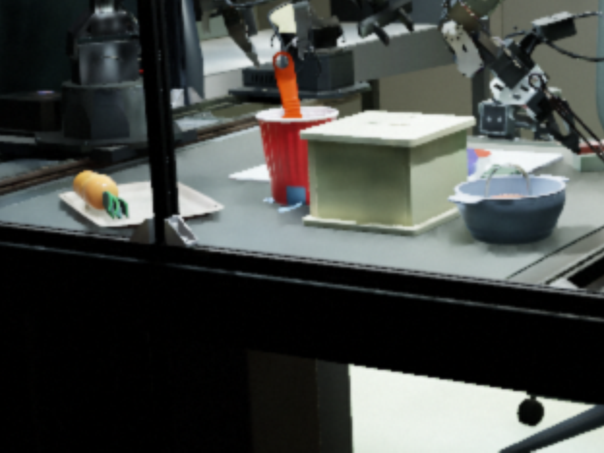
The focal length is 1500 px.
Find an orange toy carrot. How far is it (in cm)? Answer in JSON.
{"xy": [105, 194], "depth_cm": 178.2}
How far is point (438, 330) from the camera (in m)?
1.447
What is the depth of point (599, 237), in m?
1.625
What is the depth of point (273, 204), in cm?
183.2
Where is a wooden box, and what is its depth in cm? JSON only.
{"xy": [361, 184], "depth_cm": 167.3}
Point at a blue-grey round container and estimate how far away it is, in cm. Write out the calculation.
Location: (500, 221)
Endpoints: (459, 211), (563, 211)
Size in pixels = 563 - 459 = 104 px
Actual size ≈ 11.1 cm
Depth = focal length · actual size / size in pixels = 1500 · 11.1 / 104 = 160.1 cm
